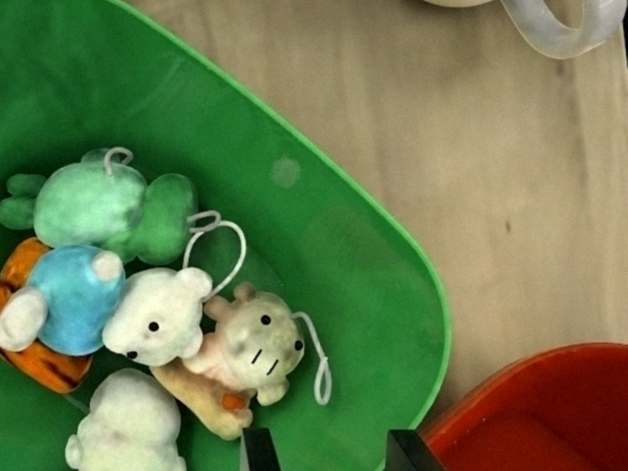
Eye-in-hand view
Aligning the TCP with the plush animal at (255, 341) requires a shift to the left.
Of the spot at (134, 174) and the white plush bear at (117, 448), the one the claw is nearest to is the white plush bear at (117, 448).
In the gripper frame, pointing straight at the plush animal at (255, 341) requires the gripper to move up.
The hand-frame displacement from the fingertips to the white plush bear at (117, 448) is 66 mm to the left, 34 mm down and 89 mm forward.
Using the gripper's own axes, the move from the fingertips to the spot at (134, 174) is 58 mm to the left, 72 mm up and 103 mm forward.
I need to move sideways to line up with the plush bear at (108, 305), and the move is 65 mm to the left.
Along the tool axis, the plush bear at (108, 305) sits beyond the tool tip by 72 mm.
